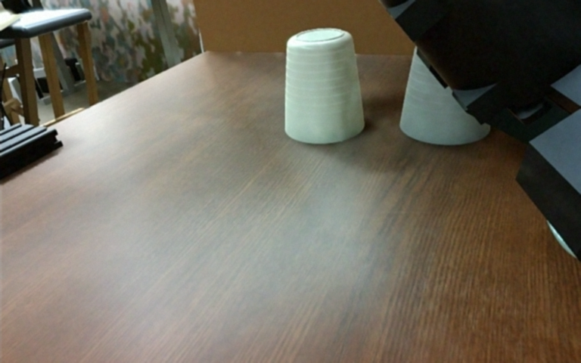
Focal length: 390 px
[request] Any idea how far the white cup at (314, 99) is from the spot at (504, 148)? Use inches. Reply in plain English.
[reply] ~6.2 inches
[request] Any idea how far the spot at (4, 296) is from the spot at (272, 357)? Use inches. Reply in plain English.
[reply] ~6.5 inches
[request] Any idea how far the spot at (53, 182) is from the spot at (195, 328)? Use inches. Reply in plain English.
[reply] ~8.8 inches
